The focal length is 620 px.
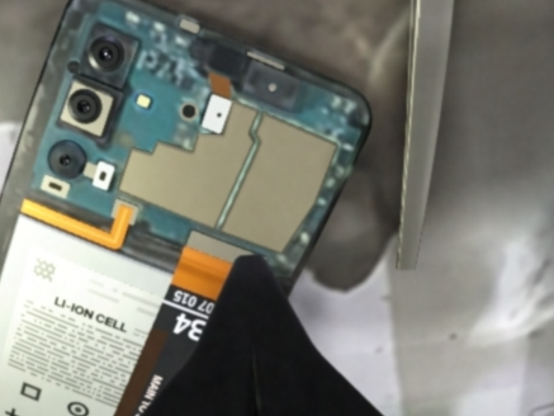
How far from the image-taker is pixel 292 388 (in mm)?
67

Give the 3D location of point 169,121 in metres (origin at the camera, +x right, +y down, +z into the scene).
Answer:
(-0.024, -0.019, 0.134)

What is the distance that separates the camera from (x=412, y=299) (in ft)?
0.524

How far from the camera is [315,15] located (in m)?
0.134

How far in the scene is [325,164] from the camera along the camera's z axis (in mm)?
138

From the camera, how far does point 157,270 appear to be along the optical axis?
0.475 ft

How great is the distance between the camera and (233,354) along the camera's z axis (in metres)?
0.075

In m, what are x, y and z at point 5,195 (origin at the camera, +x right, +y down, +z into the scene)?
(-0.064, -0.001, 0.138)

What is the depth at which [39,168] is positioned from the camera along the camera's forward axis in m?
0.136

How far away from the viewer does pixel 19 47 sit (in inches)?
5.17

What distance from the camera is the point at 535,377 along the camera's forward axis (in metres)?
0.173

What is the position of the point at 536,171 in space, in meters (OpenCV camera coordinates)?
(0.067, -0.007, 0.150)

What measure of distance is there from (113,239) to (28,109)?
0.117 feet
